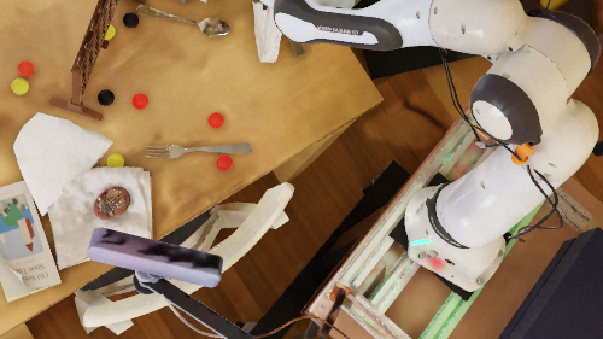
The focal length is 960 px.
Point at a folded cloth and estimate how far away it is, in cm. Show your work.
Location: (69, 246)
Endpoints: (51, 226), (151, 194)
Apparent size = √((151 − 51)² + (226 − 194)²) = 105 px
True size ≈ 18.9 cm
Depth = focal length × true size ÷ apparent size = 960 × 18.9 ÷ 105 = 172.8 cm
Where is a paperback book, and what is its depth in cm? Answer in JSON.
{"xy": [16, 231], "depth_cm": 173.0}
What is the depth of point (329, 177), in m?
2.728
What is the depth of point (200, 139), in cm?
189.6
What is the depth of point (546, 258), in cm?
203.5
